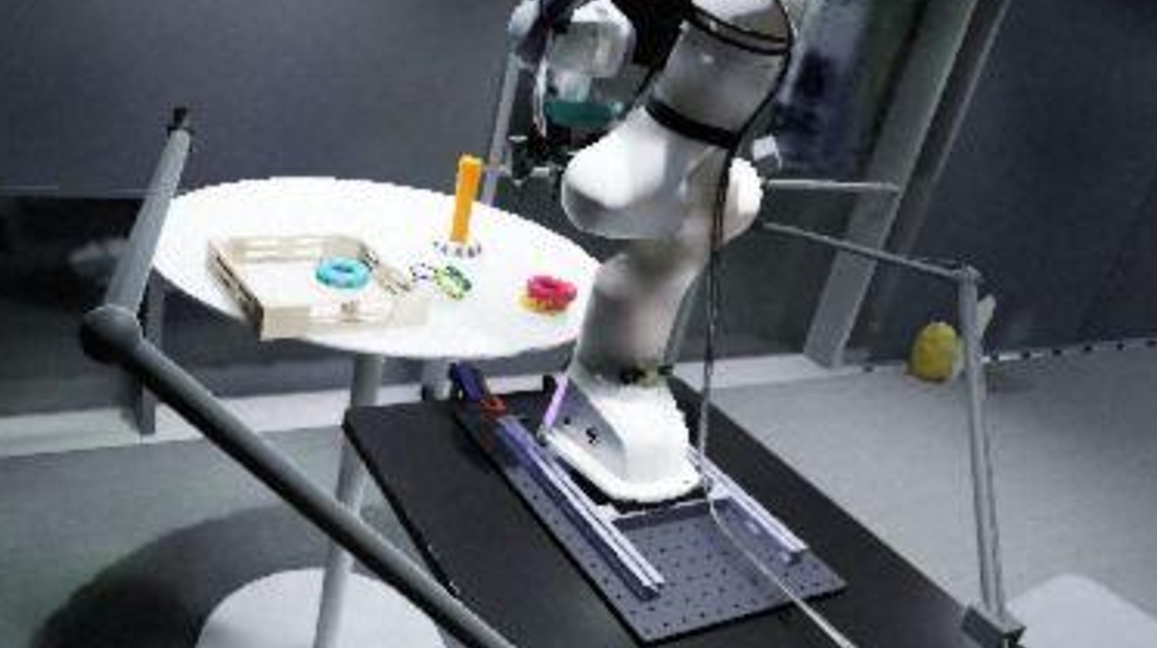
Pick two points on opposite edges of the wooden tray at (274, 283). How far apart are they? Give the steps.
Actual size ≈ 31.0 cm
Edge pixels: (223, 288), (412, 281)
Size in the image = √((412 − 223)² + (288 − 281)²) = 189 px
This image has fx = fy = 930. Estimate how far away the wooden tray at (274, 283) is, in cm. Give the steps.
Depth = focal length × actual size / size in the image = 930 × 31.0 / 189 = 152.5 cm
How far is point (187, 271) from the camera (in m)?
1.578
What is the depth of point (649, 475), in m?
1.119
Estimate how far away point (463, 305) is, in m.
1.633
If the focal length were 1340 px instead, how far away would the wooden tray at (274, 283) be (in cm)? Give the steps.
Depth = focal length × actual size / size in the image = 1340 × 31.0 / 189 = 219.8 cm
